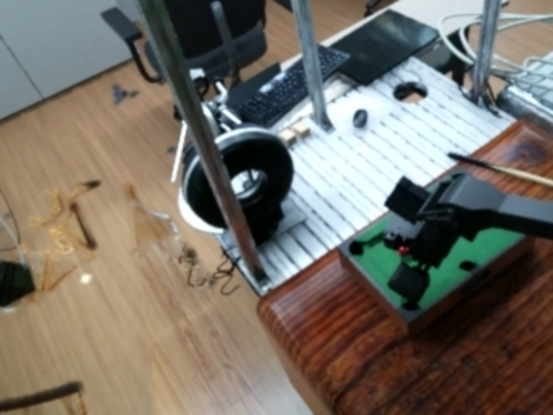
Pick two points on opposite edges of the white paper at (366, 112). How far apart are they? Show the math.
True span: about 16.1 cm
Edge pixels: (335, 126), (386, 104)
Apparent span = sqrt((386 - 335)^2 + (126 - 104)^2) = 56 px
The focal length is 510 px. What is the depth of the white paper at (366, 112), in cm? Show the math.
Distance from the camera = focal length * true span / apparent span = 510 * 16.1 / 56 = 146.6 cm
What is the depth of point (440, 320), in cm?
101.2
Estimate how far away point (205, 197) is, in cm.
103.8
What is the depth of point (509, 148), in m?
1.271
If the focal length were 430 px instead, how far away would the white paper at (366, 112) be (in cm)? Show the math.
Distance from the camera = focal length * true span / apparent span = 430 * 16.1 / 56 = 123.6 cm
